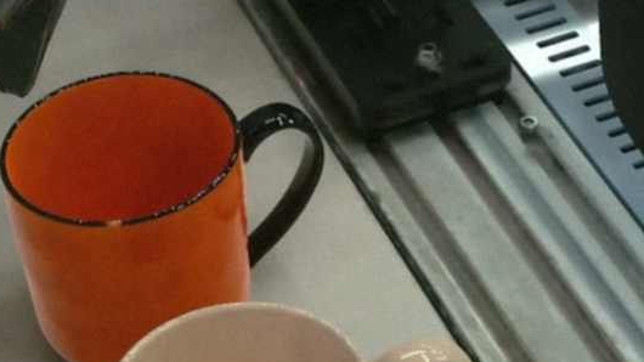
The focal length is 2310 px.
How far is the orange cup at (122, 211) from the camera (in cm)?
86.9
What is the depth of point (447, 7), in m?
1.00
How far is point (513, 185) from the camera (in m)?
0.95
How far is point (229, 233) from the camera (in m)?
0.85
